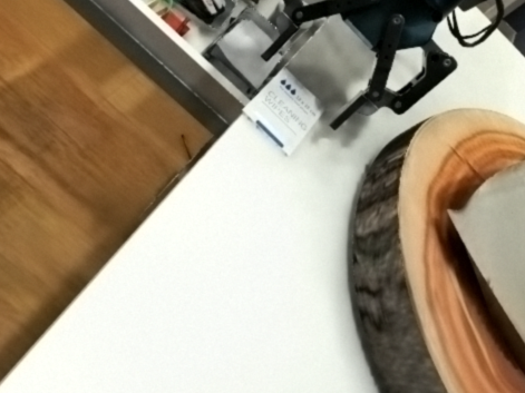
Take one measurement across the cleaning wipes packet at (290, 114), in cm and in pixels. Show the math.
Actual span ≈ 5.3 cm
Endpoints: (264, 87), (307, 131)
Span in the image = √((307 - 264)² + (131 - 87)²) = 62 px
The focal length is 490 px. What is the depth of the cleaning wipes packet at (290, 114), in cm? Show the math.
Distance = focal length · actual span / span in the image = 490 · 5.3 / 62 = 41.9 cm
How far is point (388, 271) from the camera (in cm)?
34.5
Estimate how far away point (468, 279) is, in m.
0.35
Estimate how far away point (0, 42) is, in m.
1.13
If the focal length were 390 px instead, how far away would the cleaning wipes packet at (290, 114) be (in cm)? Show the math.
Distance = focal length · actual span / span in the image = 390 · 5.3 / 62 = 33.3 cm
